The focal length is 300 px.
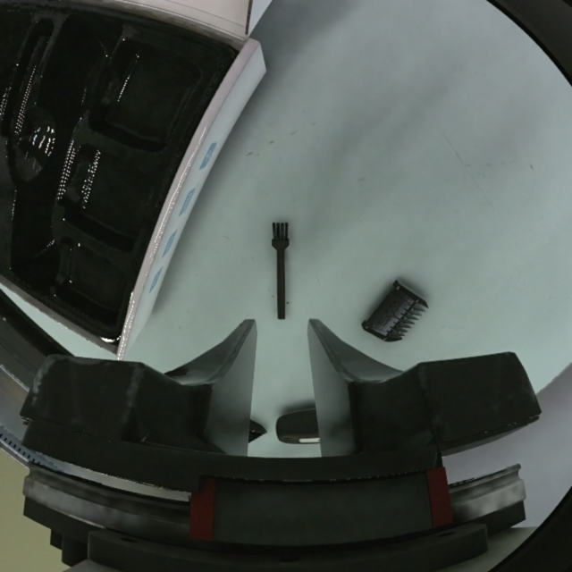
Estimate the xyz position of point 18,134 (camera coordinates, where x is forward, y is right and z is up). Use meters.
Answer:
(0.119, -0.174, 0.098)

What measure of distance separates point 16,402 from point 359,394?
0.59m

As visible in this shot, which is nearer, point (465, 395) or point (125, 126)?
point (465, 395)

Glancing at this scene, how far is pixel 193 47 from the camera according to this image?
10.6 cm

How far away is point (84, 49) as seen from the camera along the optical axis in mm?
115

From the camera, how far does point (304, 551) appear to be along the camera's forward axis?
0.087ft

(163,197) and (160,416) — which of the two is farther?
(163,197)

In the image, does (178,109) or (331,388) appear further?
(178,109)

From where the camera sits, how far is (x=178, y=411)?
0.05m

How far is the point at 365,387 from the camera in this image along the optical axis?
0.06 m

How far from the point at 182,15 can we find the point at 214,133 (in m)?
0.07

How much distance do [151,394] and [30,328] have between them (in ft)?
1.25

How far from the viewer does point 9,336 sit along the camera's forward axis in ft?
0.85

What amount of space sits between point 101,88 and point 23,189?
0.09 meters

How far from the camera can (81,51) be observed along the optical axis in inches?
4.52

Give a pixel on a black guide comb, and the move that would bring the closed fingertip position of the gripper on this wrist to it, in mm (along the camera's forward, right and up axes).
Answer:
(389, 324), offset (85, 86, -16)

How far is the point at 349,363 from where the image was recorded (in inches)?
3.45

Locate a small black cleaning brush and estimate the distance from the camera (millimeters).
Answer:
[281,262], 215 millimeters

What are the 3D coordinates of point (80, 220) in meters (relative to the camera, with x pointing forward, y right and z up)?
(0.154, -0.130, 0.042)
